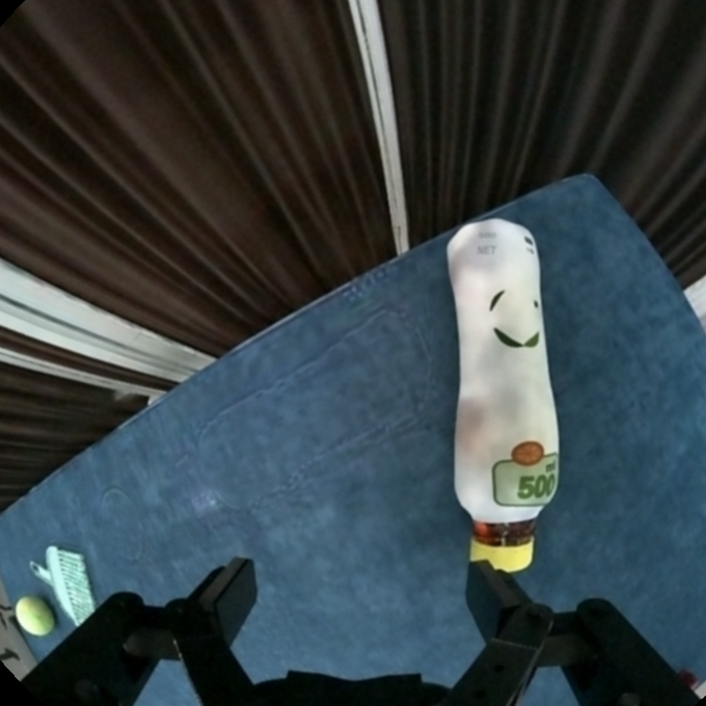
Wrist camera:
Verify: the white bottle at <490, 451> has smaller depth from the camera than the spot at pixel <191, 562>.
yes

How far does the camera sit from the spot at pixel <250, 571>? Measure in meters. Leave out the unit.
0.11

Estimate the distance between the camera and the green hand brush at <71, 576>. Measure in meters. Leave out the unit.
0.26

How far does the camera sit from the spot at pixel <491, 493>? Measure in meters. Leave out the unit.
0.16

